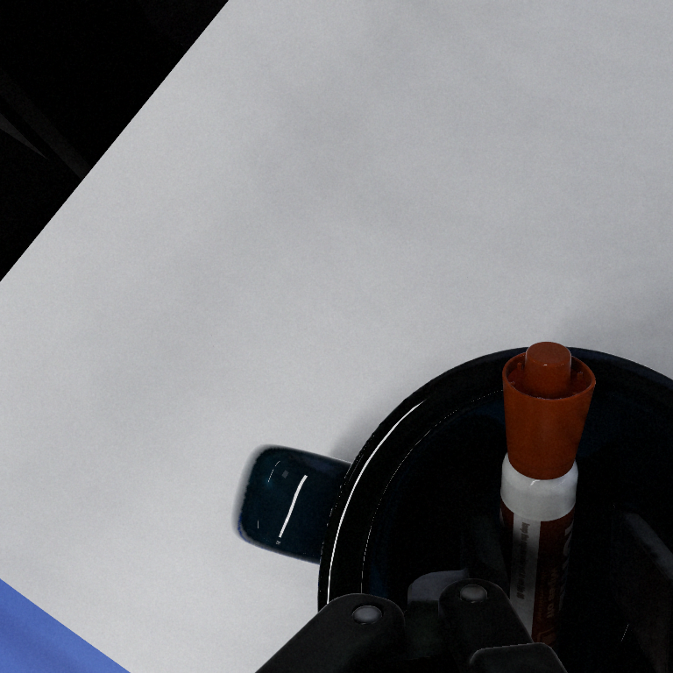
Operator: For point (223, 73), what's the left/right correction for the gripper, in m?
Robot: 0.114 m left
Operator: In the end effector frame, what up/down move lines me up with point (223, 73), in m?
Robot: 0.142 m up
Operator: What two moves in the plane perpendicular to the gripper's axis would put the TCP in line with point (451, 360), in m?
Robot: 0.019 m left; 0.029 m up
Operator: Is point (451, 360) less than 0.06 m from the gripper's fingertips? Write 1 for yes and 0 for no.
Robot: 0
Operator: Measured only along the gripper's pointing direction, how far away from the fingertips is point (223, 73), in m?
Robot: around 0.147 m
